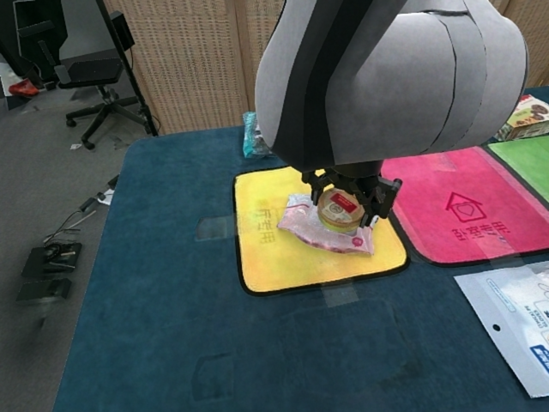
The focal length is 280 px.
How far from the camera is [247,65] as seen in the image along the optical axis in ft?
3.59

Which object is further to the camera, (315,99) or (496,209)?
(496,209)

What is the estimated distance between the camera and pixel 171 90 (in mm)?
1241

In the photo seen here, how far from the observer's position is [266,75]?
17.3cm

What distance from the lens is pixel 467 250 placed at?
490 millimetres

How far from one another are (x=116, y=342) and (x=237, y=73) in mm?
1022

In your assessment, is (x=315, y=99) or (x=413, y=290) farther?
(x=413, y=290)

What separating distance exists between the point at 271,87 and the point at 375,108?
0.203 feet

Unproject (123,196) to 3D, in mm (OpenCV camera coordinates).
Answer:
(-325, -21, 609)

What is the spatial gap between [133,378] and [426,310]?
0.43 metres

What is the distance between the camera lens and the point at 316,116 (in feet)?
0.52

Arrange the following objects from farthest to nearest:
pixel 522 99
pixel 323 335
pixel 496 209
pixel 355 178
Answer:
pixel 522 99, pixel 496 209, pixel 323 335, pixel 355 178

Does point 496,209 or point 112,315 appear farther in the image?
point 496,209

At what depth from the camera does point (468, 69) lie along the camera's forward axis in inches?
6.47

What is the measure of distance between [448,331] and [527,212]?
30.9 centimetres

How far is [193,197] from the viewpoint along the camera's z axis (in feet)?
1.96

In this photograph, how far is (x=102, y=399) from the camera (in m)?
0.37

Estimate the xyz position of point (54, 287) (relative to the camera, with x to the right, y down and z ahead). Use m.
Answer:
(-0.931, 0.343, 1.202)

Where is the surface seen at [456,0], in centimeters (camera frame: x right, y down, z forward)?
(11.3, -12.7, 17.5)

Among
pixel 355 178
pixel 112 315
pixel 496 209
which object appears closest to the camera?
pixel 355 178

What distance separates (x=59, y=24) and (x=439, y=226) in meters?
2.08

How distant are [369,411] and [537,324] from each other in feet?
0.89

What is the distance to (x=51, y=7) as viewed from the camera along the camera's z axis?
4.929 feet
